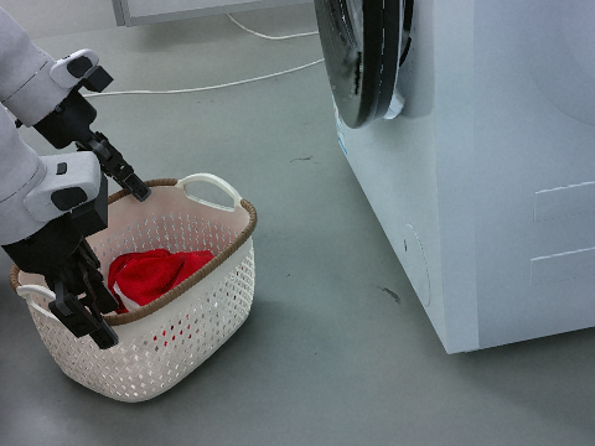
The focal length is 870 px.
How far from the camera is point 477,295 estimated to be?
3.336 feet

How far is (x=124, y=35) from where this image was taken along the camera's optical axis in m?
2.230

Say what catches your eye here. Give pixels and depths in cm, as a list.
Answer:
- washing machine filter cover (413, 252): 111.4 cm

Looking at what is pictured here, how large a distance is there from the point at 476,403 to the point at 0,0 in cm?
208.4

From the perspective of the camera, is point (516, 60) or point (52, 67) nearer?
point (516, 60)

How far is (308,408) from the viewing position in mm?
1044

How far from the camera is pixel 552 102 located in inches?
35.46

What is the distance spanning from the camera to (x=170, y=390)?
1092 mm

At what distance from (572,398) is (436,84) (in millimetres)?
416

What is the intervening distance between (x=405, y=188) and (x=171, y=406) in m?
0.392

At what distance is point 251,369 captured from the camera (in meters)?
1.111

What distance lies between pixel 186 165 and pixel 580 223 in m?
0.811

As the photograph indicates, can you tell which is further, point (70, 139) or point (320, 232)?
point (320, 232)

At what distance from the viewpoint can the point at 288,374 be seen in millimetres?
1097

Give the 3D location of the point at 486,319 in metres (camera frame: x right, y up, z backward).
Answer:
(0.225, -0.115, -1.038)

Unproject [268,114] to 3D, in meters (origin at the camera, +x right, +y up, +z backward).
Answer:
(-0.058, 0.217, -1.752)

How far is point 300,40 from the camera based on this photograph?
2.090 meters

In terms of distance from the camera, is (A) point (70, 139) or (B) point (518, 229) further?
(A) point (70, 139)
